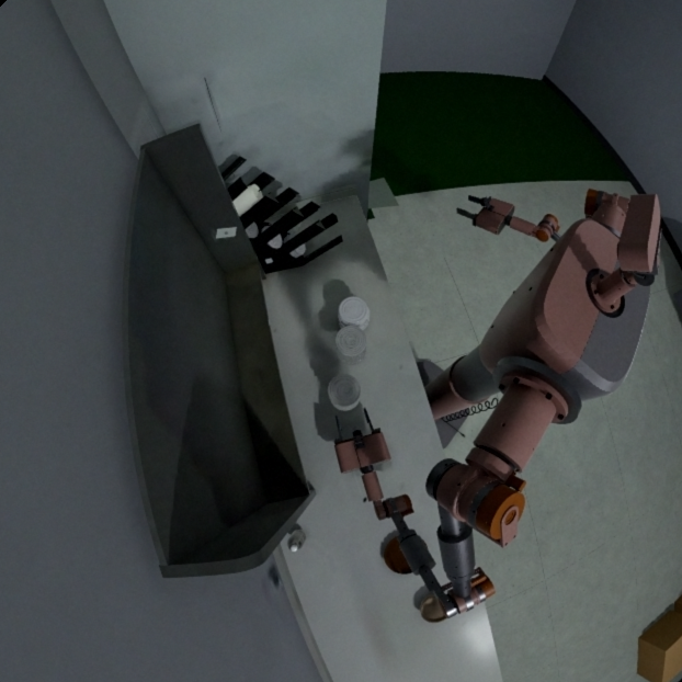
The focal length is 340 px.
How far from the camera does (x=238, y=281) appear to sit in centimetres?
110.5

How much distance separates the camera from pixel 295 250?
1.173 metres

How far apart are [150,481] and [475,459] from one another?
457mm

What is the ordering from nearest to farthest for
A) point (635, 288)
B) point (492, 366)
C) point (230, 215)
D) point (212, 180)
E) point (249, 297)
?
point (635, 288) → point (492, 366) → point (212, 180) → point (230, 215) → point (249, 297)

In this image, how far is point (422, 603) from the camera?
0.846 m

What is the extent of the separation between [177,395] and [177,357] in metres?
0.078

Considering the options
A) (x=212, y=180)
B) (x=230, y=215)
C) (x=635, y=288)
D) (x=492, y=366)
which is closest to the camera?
(x=635, y=288)

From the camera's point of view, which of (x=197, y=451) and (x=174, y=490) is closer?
(x=174, y=490)

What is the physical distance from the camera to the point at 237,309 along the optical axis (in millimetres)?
1073

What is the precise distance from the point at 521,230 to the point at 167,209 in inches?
39.87

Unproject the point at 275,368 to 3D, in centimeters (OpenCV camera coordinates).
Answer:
(-19.7, 8.4, 101.0)

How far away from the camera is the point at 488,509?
0.377 meters

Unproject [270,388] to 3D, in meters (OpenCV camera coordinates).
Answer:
(-0.211, 0.141, 0.992)

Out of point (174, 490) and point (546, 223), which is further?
point (546, 223)

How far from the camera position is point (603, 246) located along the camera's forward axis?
464 millimetres

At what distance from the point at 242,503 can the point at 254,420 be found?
0.301 metres

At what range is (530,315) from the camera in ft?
1.470

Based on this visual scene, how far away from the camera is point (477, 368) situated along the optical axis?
0.874 metres

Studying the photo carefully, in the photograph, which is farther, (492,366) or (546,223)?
(546,223)

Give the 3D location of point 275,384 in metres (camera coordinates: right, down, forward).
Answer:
(-0.195, 0.128, 0.996)

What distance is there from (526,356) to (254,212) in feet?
2.634

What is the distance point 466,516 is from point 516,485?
84 mm

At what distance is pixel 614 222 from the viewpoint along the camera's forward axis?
546mm
